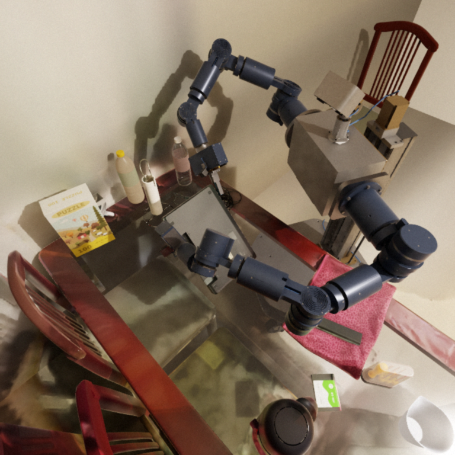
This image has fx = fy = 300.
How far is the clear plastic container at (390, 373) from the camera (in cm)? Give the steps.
True span ≈ 12.4 cm
Edges: (365, 368), (410, 378)
Apparent span = √((410 - 365)² + (378 - 368)²) = 46 px
Depth = focal length · true span / apparent span = 300 · 12.4 / 46 = 80.9 cm
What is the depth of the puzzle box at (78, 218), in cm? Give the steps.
True span ≈ 16.4 cm
Edges: (56, 231), (98, 208)
Apparent span = √((98 - 56)² + (231 - 208)²) = 48 px
Depth = focal length · true span / apparent span = 300 · 16.4 / 48 = 102.5 cm
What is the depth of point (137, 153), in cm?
133.5
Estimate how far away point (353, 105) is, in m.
0.810
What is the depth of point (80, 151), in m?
1.138
